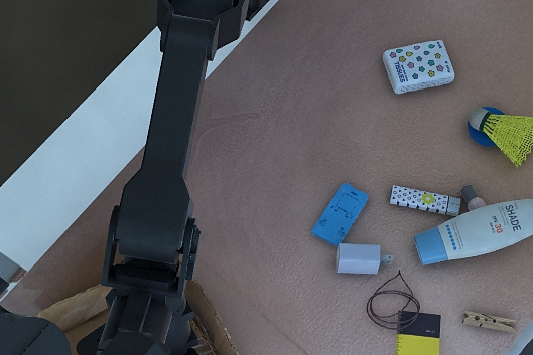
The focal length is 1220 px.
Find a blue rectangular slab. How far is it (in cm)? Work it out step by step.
Location: (346, 211)
Opposite edges: (327, 206), (353, 222)
Size in the image = √((353 − 327)² + (222 − 206)²) = 31 px
Real size ≈ 3.7 cm
Distance = focal length × real size ÷ size in the image = 1220 × 3.7 ÷ 31 = 145.6 cm
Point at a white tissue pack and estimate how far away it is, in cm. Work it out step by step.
Location: (424, 69)
Opposite edges: (387, 73), (449, 60)
Size in the image = √((449 − 387)² + (73 − 60)²) = 63 px
Real size ≈ 7.9 cm
Distance = focal length × real size ÷ size in the image = 1220 × 7.9 ÷ 63 = 153.0 cm
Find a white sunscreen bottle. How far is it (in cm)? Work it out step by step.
Location: (493, 230)
Opposite edges: (484, 206), (498, 249)
Size in the image = √((498 − 484)² + (249 − 206)²) = 45 px
Real size ≈ 5.5 cm
Distance = focal length × real size ÷ size in the image = 1220 × 5.5 ÷ 45 = 149.1 cm
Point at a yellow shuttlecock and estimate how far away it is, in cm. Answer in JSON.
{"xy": [482, 121], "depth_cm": 147.8}
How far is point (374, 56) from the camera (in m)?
1.55
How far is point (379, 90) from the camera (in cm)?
152.8
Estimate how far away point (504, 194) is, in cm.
148.3
